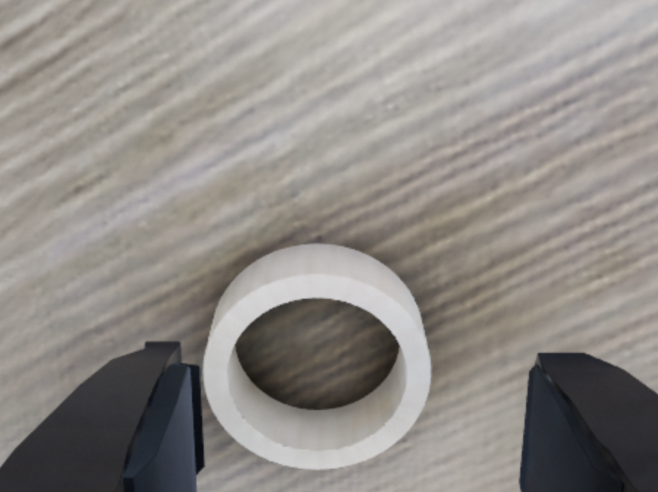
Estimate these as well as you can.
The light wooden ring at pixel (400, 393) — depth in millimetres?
153
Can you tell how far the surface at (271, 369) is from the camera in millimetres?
165
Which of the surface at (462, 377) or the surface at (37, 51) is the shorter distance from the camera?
surface at (37, 51)
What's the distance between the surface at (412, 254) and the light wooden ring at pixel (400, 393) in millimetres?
26
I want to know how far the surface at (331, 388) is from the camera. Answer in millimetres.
167
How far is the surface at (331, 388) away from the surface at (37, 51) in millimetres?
84
